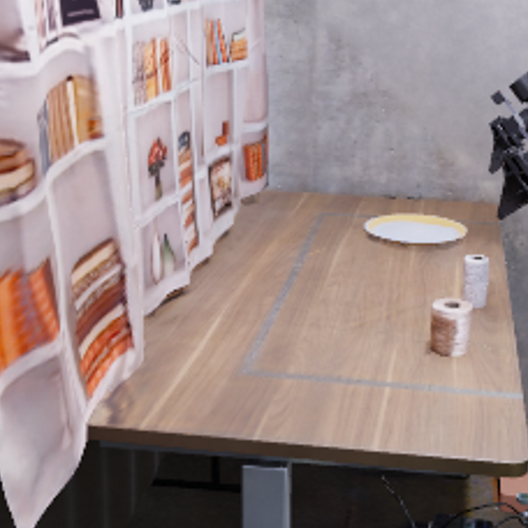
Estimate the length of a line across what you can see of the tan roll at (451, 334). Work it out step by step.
Real span ≈ 10.4 cm
Edge pixels: (451, 298), (451, 356)
Apparent span = 356 − 298 = 58 px
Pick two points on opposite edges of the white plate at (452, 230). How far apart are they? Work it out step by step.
Real span ≈ 26.1 cm
Edge pixels: (366, 230), (467, 230)
Apparent span = 467 − 366 = 101 px
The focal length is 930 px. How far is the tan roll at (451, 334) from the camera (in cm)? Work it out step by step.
Distance = focal length × real span ÷ apparent span = 930 × 10.4 ÷ 58 = 166.8 cm
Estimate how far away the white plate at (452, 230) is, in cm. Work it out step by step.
Distance = focal length × real span ÷ apparent span = 930 × 26.1 ÷ 101 = 240.3 cm
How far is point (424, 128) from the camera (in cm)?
267.9
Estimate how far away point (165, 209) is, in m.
1.807
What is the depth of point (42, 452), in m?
1.221
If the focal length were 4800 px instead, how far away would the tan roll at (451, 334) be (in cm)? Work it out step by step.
Distance = focal length × real span ÷ apparent span = 4800 × 10.4 ÷ 58 = 860.7 cm
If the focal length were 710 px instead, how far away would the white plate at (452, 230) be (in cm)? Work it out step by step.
Distance = focal length × real span ÷ apparent span = 710 × 26.1 ÷ 101 = 183.5 cm
